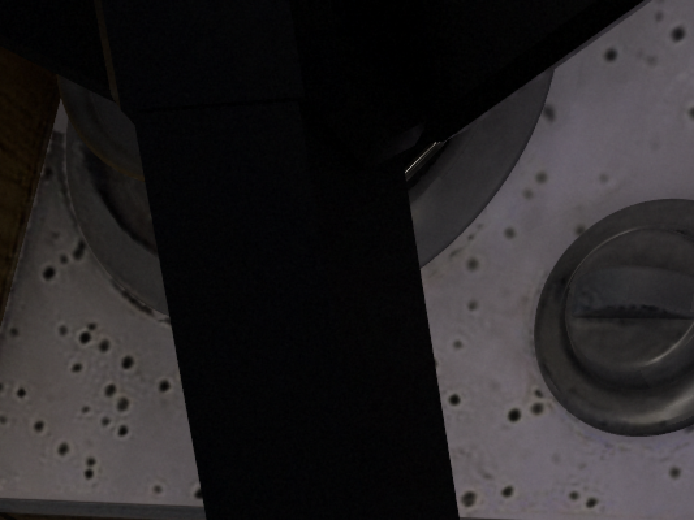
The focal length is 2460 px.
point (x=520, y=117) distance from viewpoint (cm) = 57.2
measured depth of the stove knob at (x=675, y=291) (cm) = 52.0
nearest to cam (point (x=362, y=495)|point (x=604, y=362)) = point (x=362, y=495)
